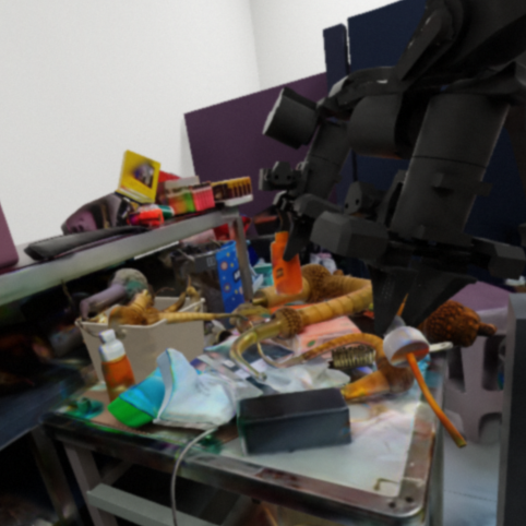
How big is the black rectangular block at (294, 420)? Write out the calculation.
Physical size ~ 12.9 cm
Endpoints: (238, 428), (349, 414)
Size in pixels = sqrt((349 - 238)**2 + (428 - 414)**2) = 112 px
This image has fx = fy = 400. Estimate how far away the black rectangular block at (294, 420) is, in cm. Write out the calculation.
Depth = focal length * physical size / size in pixels = 400 * 12.9 / 112 = 46.1 cm
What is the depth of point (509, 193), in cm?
152.3
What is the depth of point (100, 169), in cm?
180.9
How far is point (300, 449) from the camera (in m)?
0.47
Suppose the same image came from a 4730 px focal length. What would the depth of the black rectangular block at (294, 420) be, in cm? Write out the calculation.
Depth = focal length * physical size / size in pixels = 4730 * 12.9 / 112 = 544.8 cm
